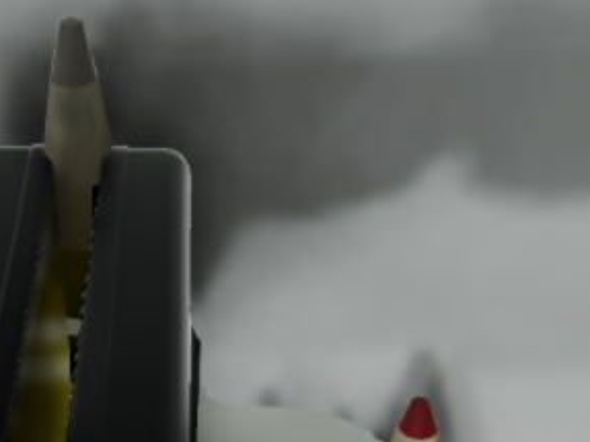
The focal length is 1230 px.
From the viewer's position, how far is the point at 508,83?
0.315 ft

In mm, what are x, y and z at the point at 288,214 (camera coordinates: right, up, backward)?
(-1, 1, -101)

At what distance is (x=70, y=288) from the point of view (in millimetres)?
92

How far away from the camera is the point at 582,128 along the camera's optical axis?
0.324ft

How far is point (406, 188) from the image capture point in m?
0.10

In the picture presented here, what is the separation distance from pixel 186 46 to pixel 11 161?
1.6cm

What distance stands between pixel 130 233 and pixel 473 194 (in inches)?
1.30

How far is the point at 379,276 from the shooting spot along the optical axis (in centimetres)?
10.5

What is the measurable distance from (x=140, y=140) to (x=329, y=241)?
0.060 feet

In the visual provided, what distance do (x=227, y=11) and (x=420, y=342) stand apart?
0.04m

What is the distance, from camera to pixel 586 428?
11.6 cm

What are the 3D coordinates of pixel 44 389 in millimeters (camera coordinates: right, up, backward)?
(-16, -11, -79)

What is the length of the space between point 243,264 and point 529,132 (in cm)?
2.6

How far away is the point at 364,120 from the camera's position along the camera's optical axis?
9.7 centimetres

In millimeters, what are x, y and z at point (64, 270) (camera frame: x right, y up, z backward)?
(-17, -4, -92)

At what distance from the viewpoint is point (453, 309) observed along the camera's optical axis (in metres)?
0.11

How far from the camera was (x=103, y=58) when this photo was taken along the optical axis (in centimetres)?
9.2
